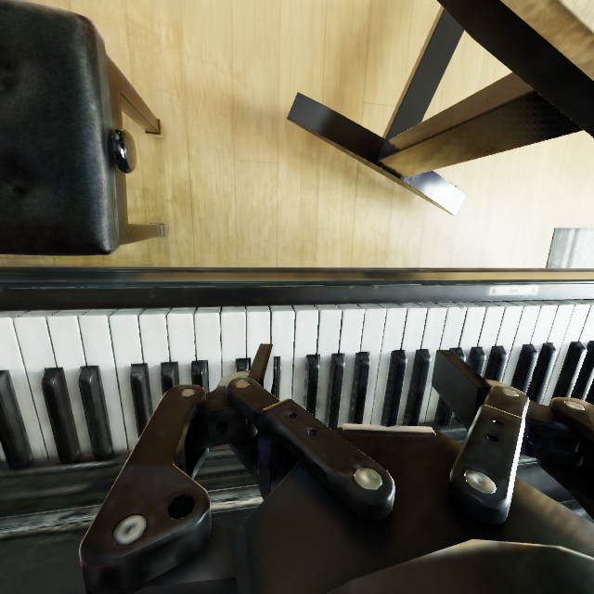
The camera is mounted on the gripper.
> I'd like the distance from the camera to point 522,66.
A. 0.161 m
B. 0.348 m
B
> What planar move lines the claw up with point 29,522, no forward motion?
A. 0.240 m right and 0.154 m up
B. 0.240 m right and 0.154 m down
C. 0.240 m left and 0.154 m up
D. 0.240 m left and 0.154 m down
D
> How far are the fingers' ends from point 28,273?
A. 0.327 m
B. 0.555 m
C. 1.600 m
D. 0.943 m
A
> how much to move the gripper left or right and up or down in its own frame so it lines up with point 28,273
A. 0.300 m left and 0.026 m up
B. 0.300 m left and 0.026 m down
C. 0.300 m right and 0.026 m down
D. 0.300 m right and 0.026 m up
A
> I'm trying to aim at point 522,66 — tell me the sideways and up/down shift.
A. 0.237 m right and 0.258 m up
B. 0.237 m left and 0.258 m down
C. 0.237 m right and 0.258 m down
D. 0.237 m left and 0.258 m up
A
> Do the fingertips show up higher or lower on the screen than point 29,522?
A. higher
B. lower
A
